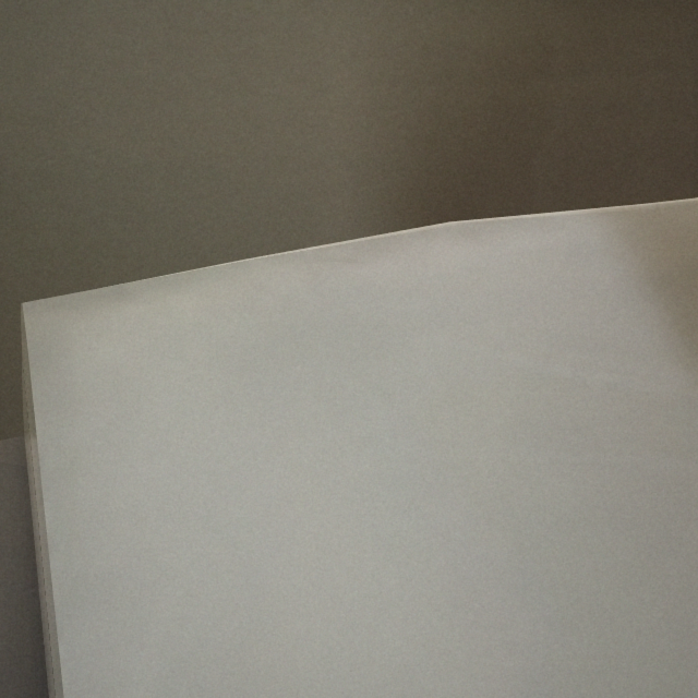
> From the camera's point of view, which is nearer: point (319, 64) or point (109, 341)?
point (109, 341)
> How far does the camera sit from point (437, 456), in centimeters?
35.0 cm
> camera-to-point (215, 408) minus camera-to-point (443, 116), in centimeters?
-39.6 cm
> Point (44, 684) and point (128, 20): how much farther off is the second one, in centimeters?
35.2 cm
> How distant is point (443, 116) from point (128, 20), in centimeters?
13.7 cm
